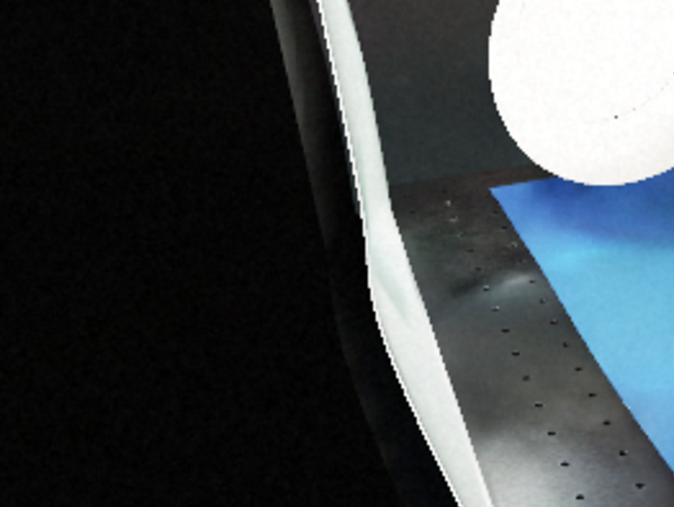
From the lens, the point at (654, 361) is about 76.5 cm away.
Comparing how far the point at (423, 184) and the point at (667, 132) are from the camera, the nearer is the point at (667, 132).
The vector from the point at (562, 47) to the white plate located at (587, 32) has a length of 2.0 cm.
